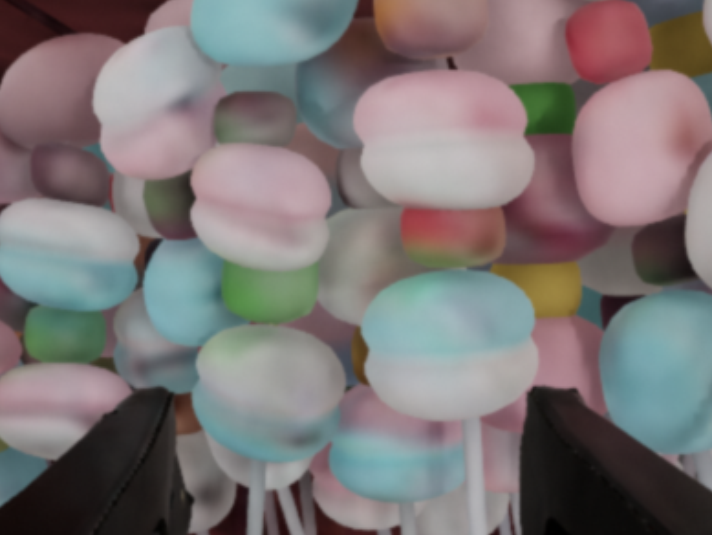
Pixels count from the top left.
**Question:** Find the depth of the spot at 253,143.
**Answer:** Depth: 16.5 cm.

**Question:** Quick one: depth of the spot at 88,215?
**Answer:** Estimated at 19.2 cm.

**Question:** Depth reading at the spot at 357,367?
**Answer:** I'd estimate 18.4 cm.

